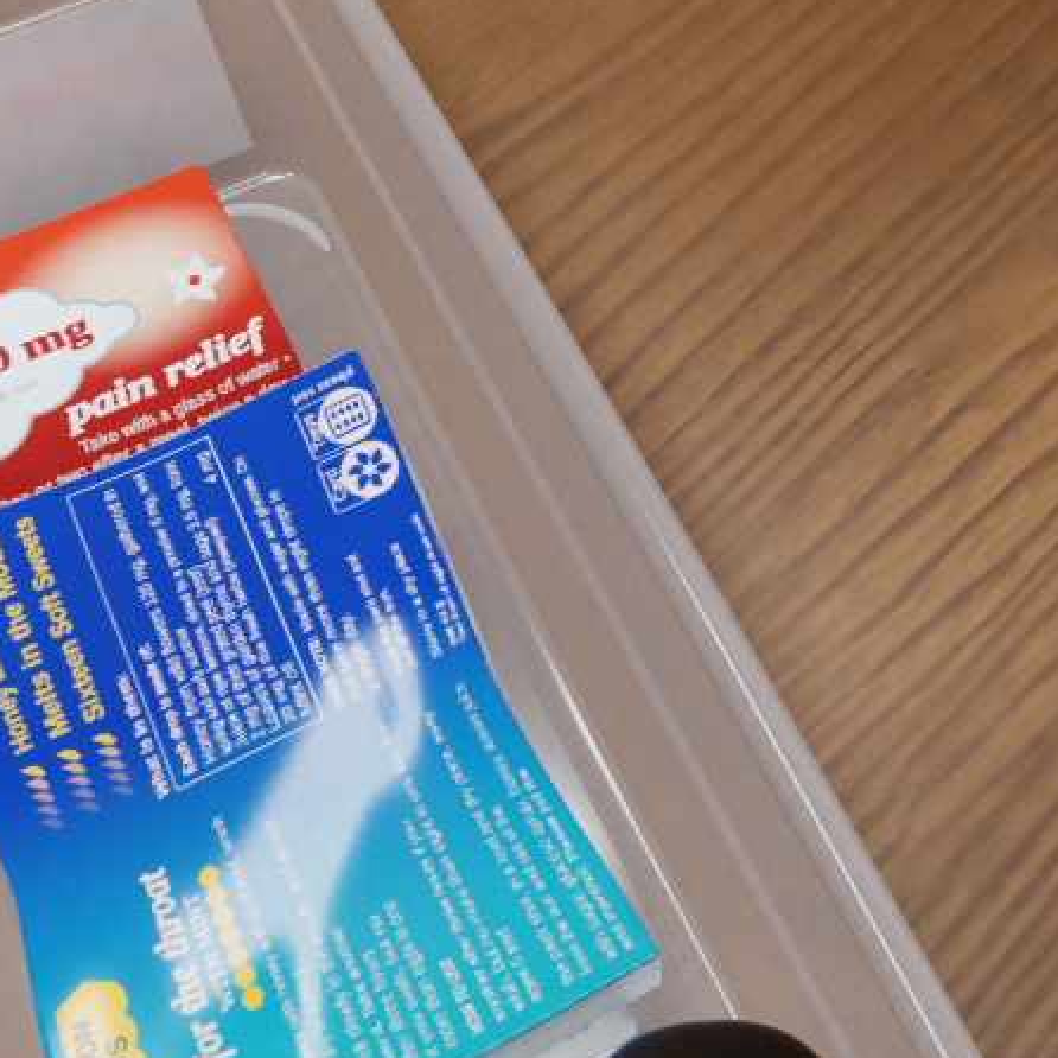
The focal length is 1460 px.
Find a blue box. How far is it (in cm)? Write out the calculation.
Location: (174, 776)
Opposite edges: (16, 912), (507, 699)
Size in pixels = √((507 - 16)² + (912 - 699)²) = 535 px
Physical size ≈ 7.4 cm
Depth = focal length × physical size / size in pixels = 1460 × 7.4 / 535 = 20.2 cm
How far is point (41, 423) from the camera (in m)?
0.281
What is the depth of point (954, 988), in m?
0.269
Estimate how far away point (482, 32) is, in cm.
36.5
